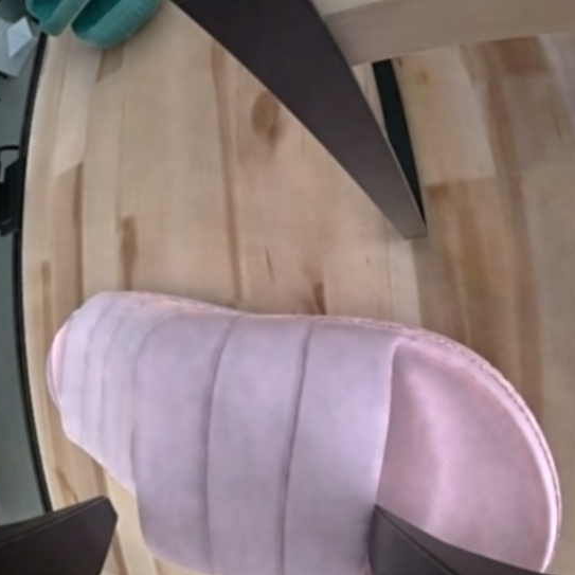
Q1. i need the depth for point (490,150)
Round it. Use a full sentence.
A1. Point (490,150) lies at roughly 0.16 m from the camera.

Q2. Tell me which of point (408,515) and point (509,128) is more distant from the lens. Use a full sentence.
A2. Comparing point (509,128) and point (408,515), the more distant object is point (509,128).

Q3. Estimate depth: point (271,507). Round it. Use a full sentence.
A3. From the lens, point (271,507) is about 0.10 m away.

Q4. please estimate depth for point (204,409)
Round it. Use a full sentence.
A4. Along the camera's viewing axis, point (204,409) is 0.11 m out.

Q5. Give an estimate of the distance between point (204,409) and point (490,150). Round it. Use a full sentence.
A5. Going straight from point (204,409) to point (490,150) covers 0.16 m.

Q6. Can you see whether point (552,510) or point (63,335) is farther from the camera? Use a full sentence.
A6. Out of point (552,510) and point (63,335), the one further from the camera is point (63,335).

Q7. Tell me the distance between point (509,128) and point (271,507). Round it. Use a full sentence.
A7. In the real scene, point (509,128) and point (271,507) are separated by 0.18 m, point to point.

